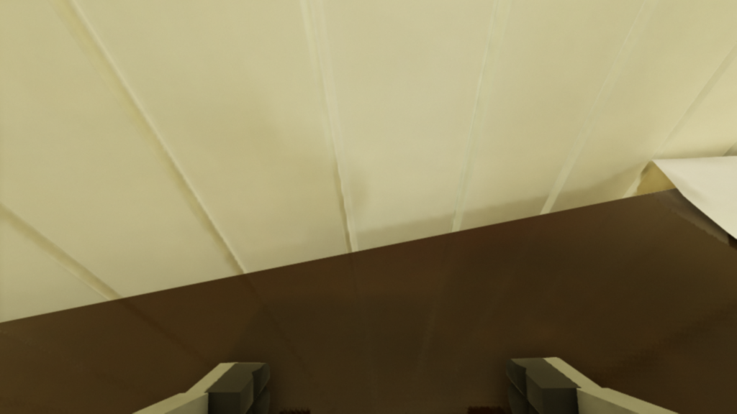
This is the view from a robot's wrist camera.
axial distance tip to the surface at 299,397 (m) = 0.019
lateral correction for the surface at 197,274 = left
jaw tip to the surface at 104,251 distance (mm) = 178
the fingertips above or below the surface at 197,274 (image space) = below
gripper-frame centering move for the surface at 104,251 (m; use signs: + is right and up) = [-0.164, 0.036]
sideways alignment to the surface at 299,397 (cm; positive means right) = -3.4
